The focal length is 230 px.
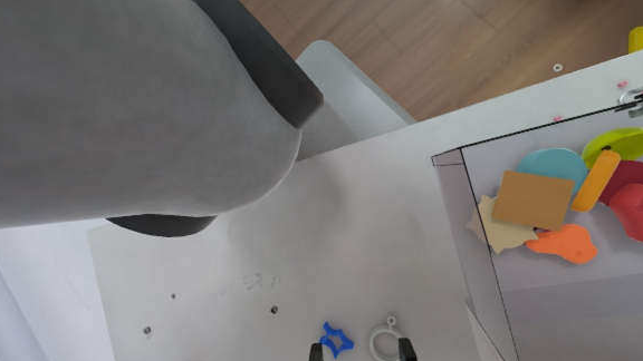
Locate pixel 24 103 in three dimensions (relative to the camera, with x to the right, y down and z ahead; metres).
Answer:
(-0.067, -0.018, 0.055)

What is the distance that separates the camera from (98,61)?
2.54 inches

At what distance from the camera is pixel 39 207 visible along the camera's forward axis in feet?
0.24

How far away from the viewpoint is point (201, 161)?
0.350 feet

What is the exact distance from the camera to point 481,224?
0.17 meters

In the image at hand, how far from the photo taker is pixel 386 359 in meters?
0.30

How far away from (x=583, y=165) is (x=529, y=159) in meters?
0.04

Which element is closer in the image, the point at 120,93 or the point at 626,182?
the point at 120,93

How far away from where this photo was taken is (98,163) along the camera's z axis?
0.07 meters

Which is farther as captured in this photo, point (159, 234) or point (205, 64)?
point (159, 234)

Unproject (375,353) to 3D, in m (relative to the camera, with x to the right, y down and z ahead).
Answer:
(0.073, 0.231, 0.299)

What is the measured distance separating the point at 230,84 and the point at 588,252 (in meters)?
0.36

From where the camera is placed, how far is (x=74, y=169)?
0.231ft

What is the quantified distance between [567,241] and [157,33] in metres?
0.36

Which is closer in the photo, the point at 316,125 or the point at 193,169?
the point at 193,169

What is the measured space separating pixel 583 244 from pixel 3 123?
0.39 meters

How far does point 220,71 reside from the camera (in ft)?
0.34
